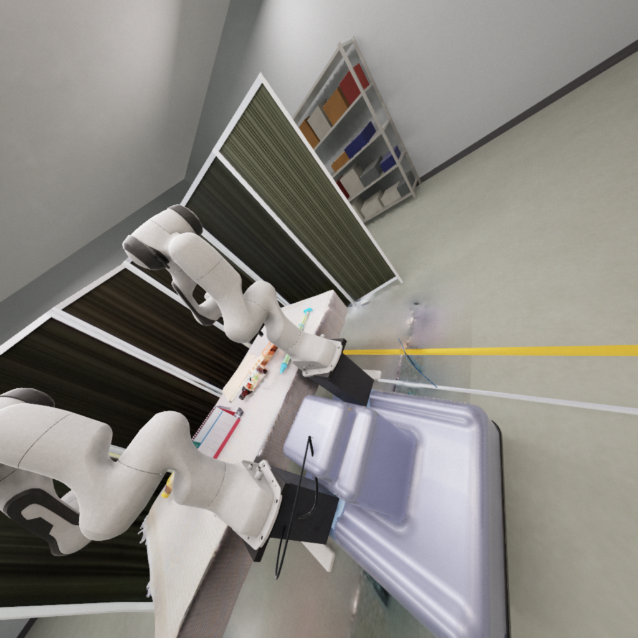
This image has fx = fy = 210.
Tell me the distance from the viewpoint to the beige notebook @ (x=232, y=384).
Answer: 4.3ft
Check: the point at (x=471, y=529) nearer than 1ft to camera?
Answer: nope
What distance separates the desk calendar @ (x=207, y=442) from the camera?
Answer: 3.1ft
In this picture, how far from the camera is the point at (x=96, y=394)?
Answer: 4.2ft
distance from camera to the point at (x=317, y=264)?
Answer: 6.2ft
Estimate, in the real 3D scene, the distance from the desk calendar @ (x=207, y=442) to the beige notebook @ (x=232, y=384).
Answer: 1.3ft
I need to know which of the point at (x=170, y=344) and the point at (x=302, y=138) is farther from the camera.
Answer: the point at (x=170, y=344)
